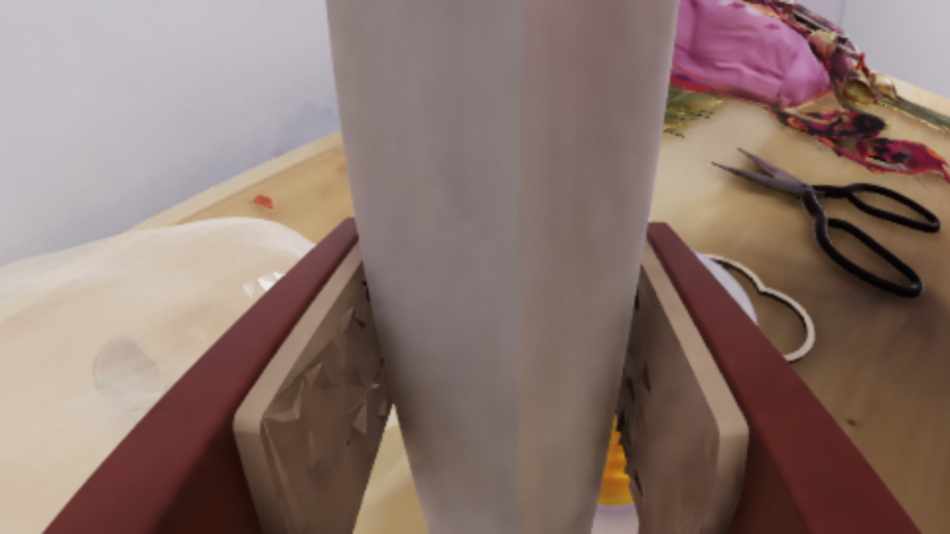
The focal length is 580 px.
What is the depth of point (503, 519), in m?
0.063
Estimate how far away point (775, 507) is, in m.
0.028
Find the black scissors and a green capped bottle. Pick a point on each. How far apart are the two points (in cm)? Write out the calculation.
Black scissors: at (809, 201), depth: about 30.3 cm
Green capped bottle: at (489, 170), depth: about 3.6 cm
Gap in the image plane: about 16.0 cm
Depth gap = 30.3 - 3.6 = 26.7 cm
Distance = sqrt(gap in the image plane^2 + depth gap^2) = sqrt(16.0^2 + 26.7^2) = 31.1 cm
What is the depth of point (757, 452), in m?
0.032
